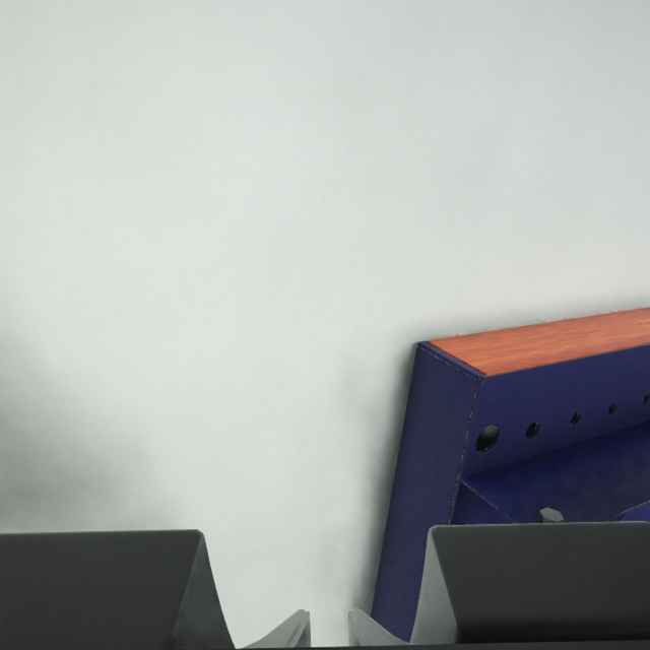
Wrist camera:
From the lens, the point at (132,504) is about 7 in away.
From the lens, the point at (119,614) is about 2 in away.
From the lens, the point at (631,247) is about 11 in away.
From the lens, the point at (639,333) is about 10 in away.
From the lens, the point at (356,377) is about 9 in away.
From the lens, the point at (180,459) is about 8 in away.
In camera coordinates, the point at (259,609) has a depth of 9 in.
